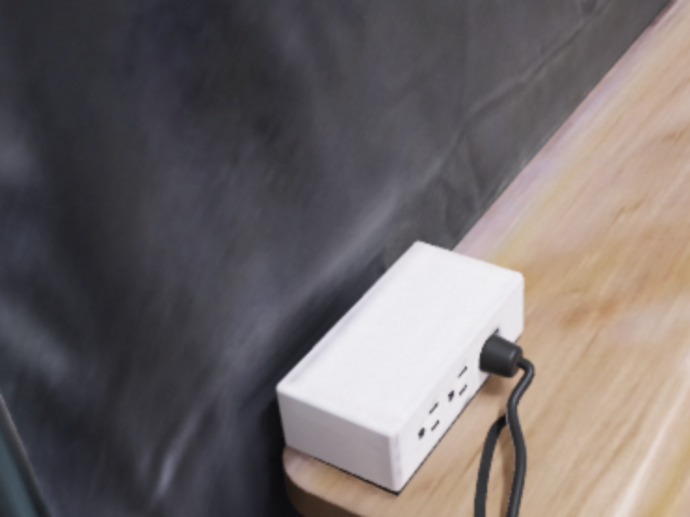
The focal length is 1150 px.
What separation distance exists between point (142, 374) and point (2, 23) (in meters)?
0.17

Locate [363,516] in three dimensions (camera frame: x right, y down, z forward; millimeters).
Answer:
(9, 128, 573)

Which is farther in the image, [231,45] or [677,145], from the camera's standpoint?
[677,145]

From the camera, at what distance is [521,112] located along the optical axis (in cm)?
76.7

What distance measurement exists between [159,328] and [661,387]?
0.29 m

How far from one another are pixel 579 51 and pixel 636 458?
349 mm

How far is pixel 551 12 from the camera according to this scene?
75.3 centimetres

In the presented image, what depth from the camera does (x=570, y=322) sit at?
67.3 centimetres

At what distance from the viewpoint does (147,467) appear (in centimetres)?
49.7

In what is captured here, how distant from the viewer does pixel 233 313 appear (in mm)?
535

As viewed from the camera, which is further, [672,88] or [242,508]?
[672,88]

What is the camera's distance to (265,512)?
63.5 cm

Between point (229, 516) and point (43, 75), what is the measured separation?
29.8cm

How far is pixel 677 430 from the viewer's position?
0.60m

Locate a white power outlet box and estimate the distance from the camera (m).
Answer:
(430, 317), 0.615 m

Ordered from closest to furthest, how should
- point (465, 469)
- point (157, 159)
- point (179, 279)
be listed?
point (157, 159)
point (179, 279)
point (465, 469)

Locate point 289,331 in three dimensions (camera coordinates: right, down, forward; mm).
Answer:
(-29, 38, 605)

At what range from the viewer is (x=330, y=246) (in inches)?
23.48
